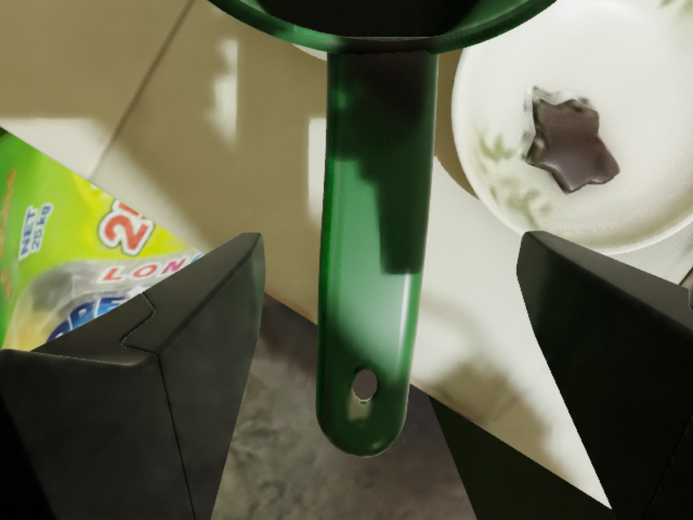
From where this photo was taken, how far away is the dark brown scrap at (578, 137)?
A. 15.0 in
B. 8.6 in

B

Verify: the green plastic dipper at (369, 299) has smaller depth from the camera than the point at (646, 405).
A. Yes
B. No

B

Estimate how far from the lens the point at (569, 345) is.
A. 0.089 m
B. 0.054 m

A

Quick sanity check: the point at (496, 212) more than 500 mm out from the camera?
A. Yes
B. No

B

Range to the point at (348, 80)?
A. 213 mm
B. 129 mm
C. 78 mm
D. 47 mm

B

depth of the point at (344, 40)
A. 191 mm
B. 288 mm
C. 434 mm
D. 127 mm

D

